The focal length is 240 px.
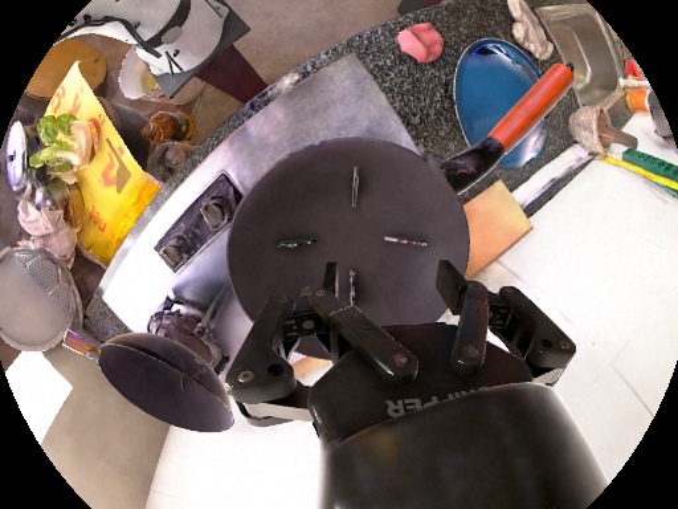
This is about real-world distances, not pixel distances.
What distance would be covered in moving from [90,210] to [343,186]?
997mm

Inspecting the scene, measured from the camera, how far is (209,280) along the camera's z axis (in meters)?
0.398

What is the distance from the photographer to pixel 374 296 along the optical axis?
0.368m

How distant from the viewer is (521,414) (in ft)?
0.095

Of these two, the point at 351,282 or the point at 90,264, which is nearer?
the point at 351,282

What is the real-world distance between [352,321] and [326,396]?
3.2 centimetres

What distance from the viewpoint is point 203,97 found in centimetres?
90.9

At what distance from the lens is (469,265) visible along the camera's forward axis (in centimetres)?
44.3

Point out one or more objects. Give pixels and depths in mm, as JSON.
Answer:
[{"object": "long white strip", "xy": [574, 154], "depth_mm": 401}, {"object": "black pan", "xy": [127, 371], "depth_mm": 364}, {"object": "yellow sheet", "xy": [122, 169], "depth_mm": 553}]

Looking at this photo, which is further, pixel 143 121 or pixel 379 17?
pixel 379 17

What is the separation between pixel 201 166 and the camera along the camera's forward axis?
318mm

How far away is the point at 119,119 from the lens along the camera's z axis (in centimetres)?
55.2

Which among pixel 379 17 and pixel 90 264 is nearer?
pixel 90 264

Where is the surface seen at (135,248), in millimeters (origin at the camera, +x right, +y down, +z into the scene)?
(-396, -12, 361)

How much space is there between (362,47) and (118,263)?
2.449 ft

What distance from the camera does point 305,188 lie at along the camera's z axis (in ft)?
0.941

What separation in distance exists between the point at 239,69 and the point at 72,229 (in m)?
0.802

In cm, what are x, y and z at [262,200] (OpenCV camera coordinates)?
(-8.6, -6.1, 26.3)
